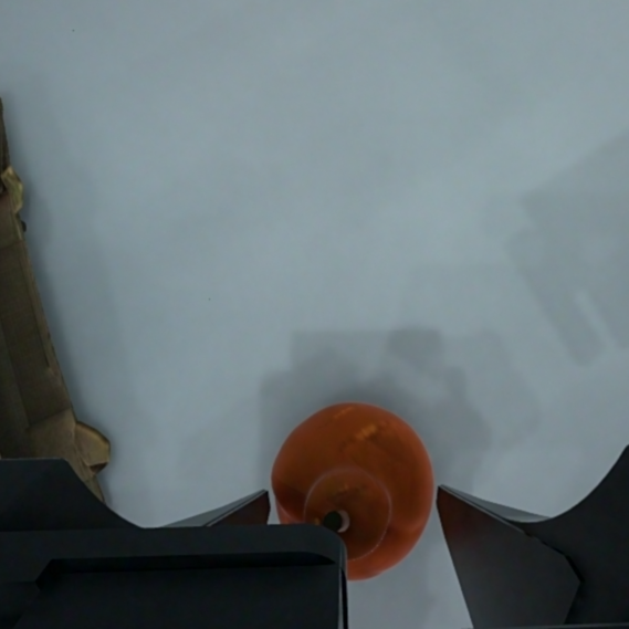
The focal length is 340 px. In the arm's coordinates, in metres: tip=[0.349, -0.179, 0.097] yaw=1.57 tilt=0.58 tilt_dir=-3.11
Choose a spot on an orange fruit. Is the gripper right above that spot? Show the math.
Orange fruit: pixel (368, 459)
Spot straight below the gripper: (355, 460)
Offset right in the picture ≈ 0.007 m
Offset up in the picture ≈ 0.015 m
Picture right, in the arm's axes = (cos(yaw), sin(yaw)) = (cos(1.57), sin(1.57)) = (0.001, 1.000)
Picture up, in the arm's axes = (-sin(yaw), cos(yaw)) = (-1.000, 0.001)
Move = offset right * picture right + offset up * picture up = 0.007 * (0.001, 1.000) + 0.015 * (-1.000, 0.001) = (-0.015, 0.007) m
Target = tip + move = (0.349, -0.179) + (-0.015, 0.007) = (0.334, -0.172) m
Distance to move = sqrt((-0.015)^2 + 0.007^2) = 0.017 m
Lined up (within 0.02 m)? 0.017 < 0.02, so yes
